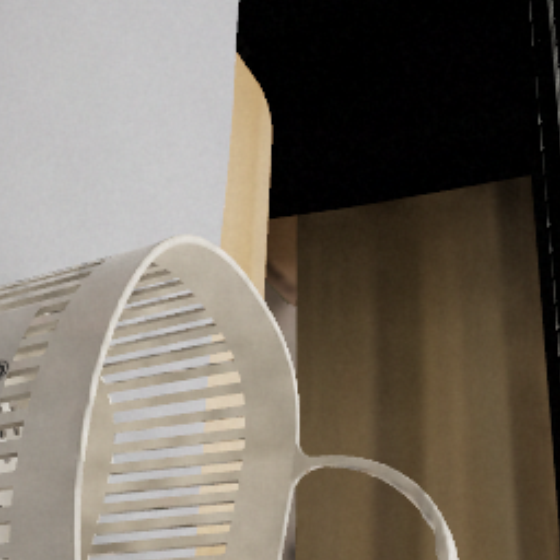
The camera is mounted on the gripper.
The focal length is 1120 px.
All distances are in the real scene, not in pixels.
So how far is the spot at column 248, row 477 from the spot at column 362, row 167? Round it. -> 1.2 m.
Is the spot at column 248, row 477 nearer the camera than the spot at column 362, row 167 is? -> Yes.
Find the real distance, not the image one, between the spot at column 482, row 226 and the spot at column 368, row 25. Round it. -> 0.4 m.
